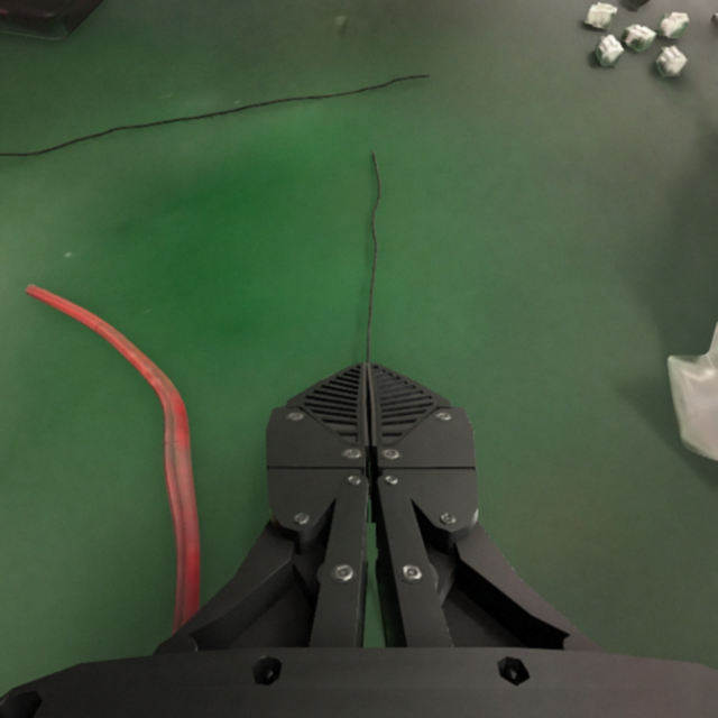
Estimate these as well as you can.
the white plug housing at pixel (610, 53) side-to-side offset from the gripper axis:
Right 16.7 centimeters.
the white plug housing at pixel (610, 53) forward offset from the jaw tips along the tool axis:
17.8 centimeters.
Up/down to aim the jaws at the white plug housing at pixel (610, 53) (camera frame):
Up.
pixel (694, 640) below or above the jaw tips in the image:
Below.
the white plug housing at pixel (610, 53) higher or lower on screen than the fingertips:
Higher.
